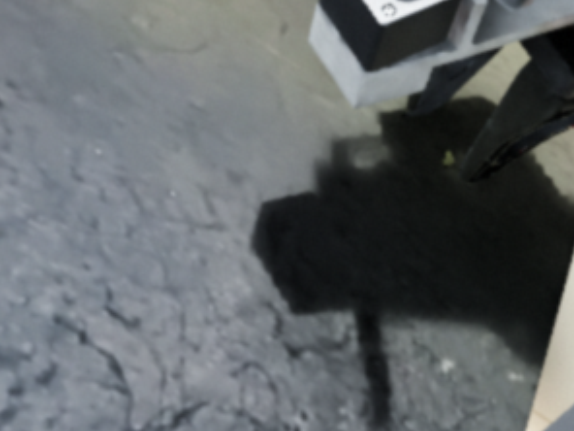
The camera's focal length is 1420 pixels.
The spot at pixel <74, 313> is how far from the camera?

I'd estimate 41.1 cm.

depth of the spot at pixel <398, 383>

Depth: 45.5 cm.

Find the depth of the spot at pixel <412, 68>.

Its depth is about 41.7 cm.

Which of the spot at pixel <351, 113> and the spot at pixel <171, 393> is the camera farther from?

The spot at pixel <351, 113>, by depth.

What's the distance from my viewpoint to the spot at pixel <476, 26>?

Roughly 40.9 cm from the viewpoint.

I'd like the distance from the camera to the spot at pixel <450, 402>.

I'd say 46.1 cm.

